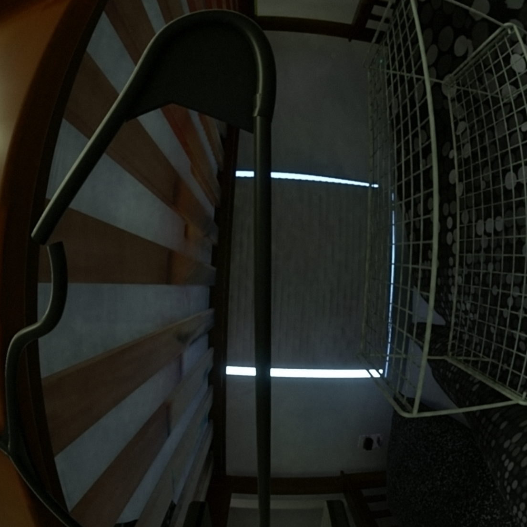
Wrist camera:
Prompt: How far is the white wire rack at 413,413 from where the fingertips are?
1. 532 millimetres
2. 267 millimetres
Response: 2.

Prompt: my fingertips and the black clothes hanger at 231,55, less than 70 millimetres apart?
1. No
2. Yes
Response: 1.

Prompt: Which way should you move, and how far in each direction, so you point directly at the surface at 39,25?
1. left: 139 millimetres; up: 243 millimetres
2. left: 139 millimetres; down: 243 millimetres
3. right: 139 millimetres; down: 243 millimetres
4. right: 139 millimetres; up: 243 millimetres
Response: 1.

Prompt: Determine whether the surface at 511,440 is within 700 millimetres of the end-effector fingertips.
1. No
2. Yes
Response: 2.

Prompt: Tell me the along-axis distance from the gripper's tips to the surface at 39,25.
1. 19 millimetres
2. 30 millimetres
3. 12 millimetres
4. 47 millimetres
Response: 4.

